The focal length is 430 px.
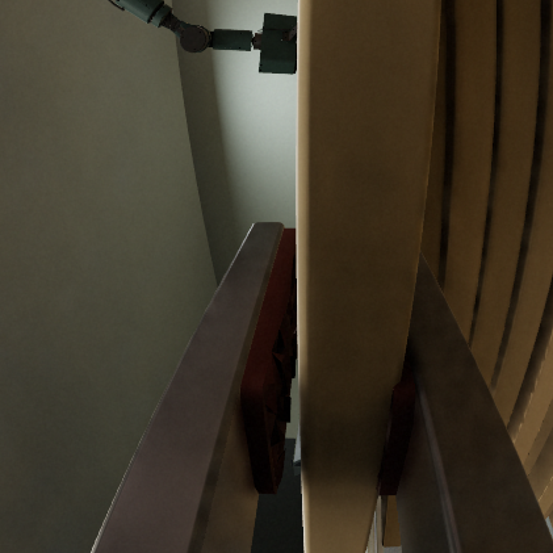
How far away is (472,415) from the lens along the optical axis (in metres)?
0.030

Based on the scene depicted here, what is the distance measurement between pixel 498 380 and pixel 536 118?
0.234ft

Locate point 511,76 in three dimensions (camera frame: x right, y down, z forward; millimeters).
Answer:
(45, -39, 68)

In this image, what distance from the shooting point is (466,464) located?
0.026 metres

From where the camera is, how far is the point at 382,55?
23 millimetres

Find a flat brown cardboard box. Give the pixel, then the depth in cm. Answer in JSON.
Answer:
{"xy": [357, 196], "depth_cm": 2.7}

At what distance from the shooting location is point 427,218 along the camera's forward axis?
0.289 feet

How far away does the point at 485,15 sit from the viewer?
63mm

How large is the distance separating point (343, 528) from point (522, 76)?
8.4cm

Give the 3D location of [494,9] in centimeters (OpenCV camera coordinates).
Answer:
(4.0, -5.1, 6.2)

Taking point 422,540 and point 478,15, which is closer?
point 422,540

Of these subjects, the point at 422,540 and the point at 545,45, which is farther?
the point at 545,45

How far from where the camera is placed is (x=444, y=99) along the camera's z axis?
0.075 metres

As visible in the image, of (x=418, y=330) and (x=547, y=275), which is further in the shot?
(x=547, y=275)

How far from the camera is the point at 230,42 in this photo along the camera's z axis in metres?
0.797

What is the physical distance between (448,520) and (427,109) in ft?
0.087

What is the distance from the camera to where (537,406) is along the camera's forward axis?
0.357ft
